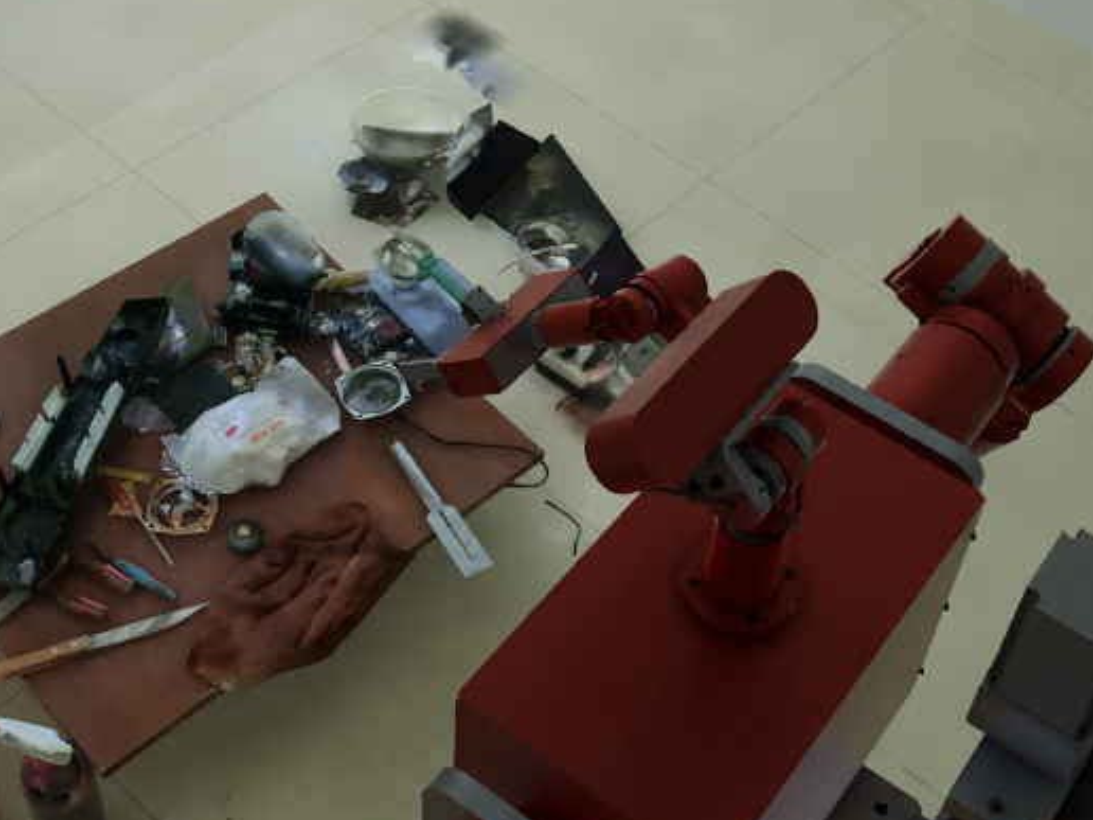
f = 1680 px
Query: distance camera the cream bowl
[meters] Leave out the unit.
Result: 2.76
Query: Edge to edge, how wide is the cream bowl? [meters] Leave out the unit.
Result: 0.17
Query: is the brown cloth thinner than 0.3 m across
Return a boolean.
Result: true
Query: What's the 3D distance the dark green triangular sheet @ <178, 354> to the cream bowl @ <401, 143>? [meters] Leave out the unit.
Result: 0.68
